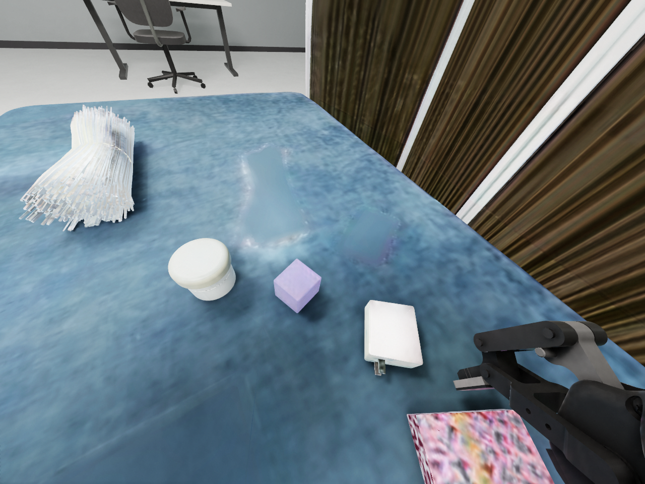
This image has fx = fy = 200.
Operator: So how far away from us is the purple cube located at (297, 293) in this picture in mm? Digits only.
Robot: 205
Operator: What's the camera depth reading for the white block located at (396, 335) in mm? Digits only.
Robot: 196
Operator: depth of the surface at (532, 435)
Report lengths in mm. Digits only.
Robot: 179
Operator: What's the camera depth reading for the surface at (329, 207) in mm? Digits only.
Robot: 342
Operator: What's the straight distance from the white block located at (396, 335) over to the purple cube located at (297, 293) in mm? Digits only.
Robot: 105
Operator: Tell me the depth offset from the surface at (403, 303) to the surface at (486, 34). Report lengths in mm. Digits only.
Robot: 351
